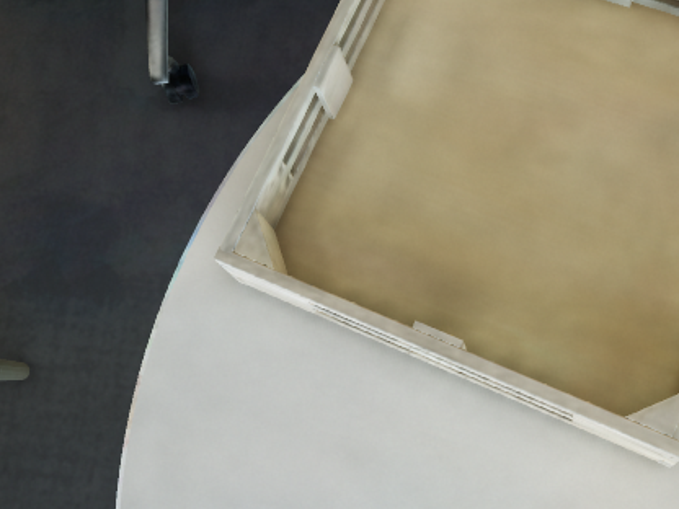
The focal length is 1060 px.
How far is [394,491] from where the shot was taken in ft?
2.137

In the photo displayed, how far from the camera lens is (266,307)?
70.1 centimetres

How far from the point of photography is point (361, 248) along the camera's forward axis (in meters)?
0.696

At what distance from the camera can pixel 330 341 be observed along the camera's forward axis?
68.6 centimetres

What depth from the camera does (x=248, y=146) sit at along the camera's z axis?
2.417 feet

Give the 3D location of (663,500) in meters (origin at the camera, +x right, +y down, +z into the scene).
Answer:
(0.192, 0.146, 0.620)

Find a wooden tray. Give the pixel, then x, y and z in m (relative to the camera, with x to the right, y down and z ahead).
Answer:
(573, 113), at (0.152, -0.091, 0.694)

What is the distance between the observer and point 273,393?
68.4 centimetres

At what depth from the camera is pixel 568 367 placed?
64.8 cm

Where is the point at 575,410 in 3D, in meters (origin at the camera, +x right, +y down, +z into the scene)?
(0.133, 0.088, 0.592)

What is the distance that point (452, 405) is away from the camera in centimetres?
66.0
